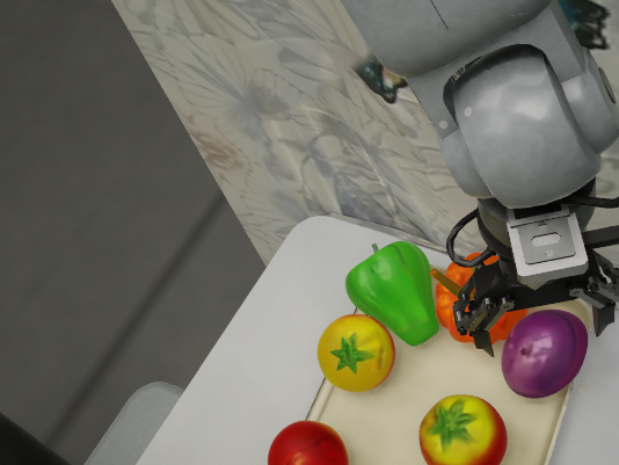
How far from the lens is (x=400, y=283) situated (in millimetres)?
783

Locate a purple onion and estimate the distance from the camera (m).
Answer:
(540,367), 0.715 m

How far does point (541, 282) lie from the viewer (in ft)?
1.707

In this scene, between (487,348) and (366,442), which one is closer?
(487,348)

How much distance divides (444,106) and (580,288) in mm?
225

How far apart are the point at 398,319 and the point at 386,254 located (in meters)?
0.062

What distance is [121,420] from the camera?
1.443 meters

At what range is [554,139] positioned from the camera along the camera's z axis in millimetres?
460

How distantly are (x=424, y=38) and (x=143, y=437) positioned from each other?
1111mm

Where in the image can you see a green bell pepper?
(390,270)

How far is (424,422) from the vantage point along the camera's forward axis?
720 mm

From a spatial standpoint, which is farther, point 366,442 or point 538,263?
point 366,442

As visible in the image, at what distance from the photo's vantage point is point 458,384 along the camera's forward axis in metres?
0.784

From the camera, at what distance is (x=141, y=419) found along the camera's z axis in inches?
56.41

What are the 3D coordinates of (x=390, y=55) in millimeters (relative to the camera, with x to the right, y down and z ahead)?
(43, -93, 457)

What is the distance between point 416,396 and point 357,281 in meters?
0.120

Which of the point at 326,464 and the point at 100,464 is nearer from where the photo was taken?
the point at 326,464

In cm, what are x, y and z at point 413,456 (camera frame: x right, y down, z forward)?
(9.2, 19.9, 75.6)

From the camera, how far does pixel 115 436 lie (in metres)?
1.427
